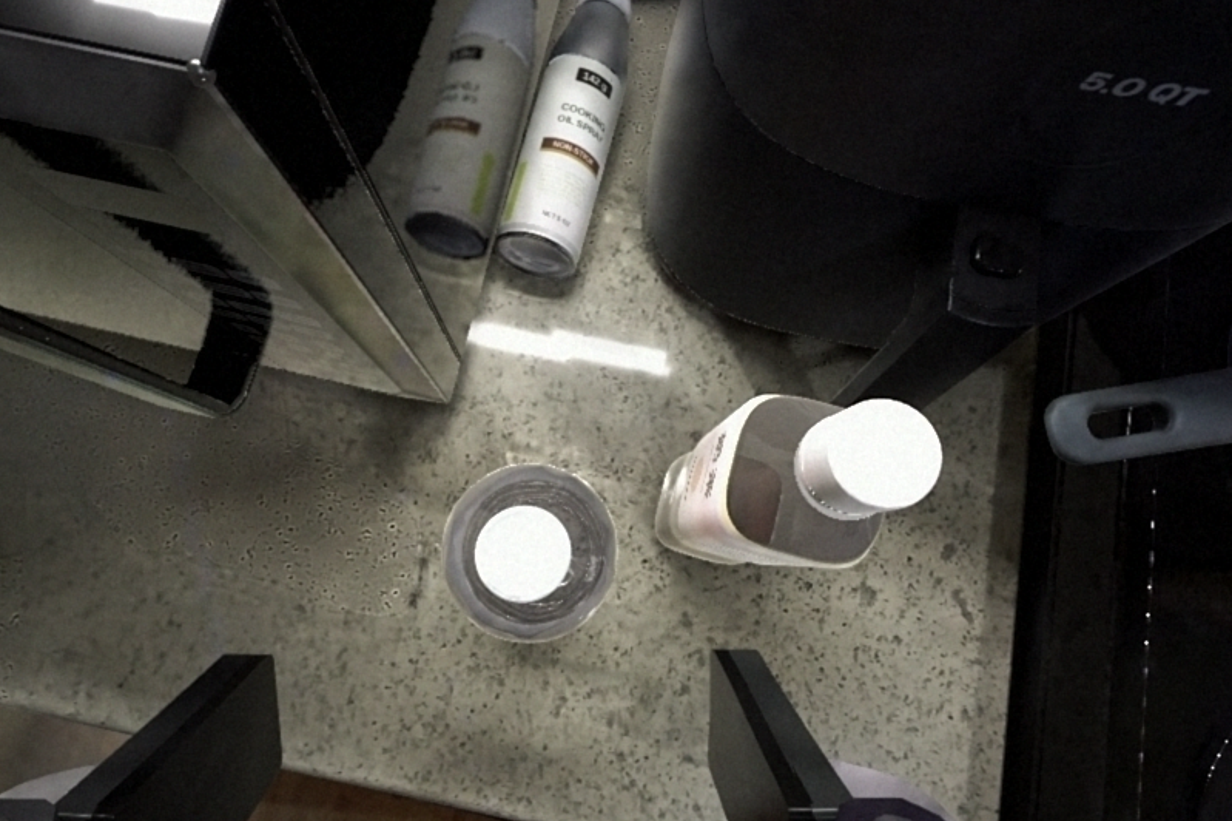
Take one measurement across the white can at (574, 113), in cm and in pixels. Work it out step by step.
Actual size ≈ 5.1 cm
Edges: (535, 103), (615, 125)
Size in pixels = √((615 - 535)² + (125 - 103)²) = 83 px
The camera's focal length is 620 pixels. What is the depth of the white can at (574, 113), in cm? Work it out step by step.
Distance from the camera = focal length · actual size / size in pixels = 620 · 5.1 / 83 = 38.1 cm
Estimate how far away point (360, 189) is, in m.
0.189
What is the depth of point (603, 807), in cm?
35.3
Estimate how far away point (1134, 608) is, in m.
0.308
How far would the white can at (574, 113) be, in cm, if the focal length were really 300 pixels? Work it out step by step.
Distance from the camera = focal length · actual size / size in pixels = 300 · 5.1 / 83 = 18.4 cm
